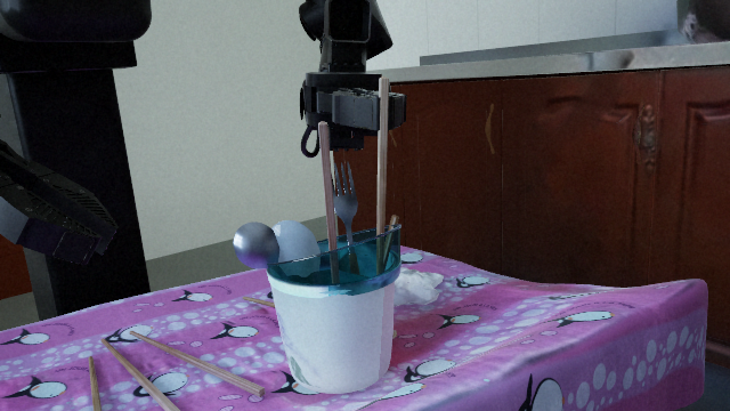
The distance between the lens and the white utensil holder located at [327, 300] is forty-six centimetres.
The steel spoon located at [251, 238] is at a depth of forty-nine centimetres.
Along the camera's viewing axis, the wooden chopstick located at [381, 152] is forty-seven centimetres out.
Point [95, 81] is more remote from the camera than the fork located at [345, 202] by thirty centimetres.
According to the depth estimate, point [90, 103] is eighty-six centimetres from the camera.
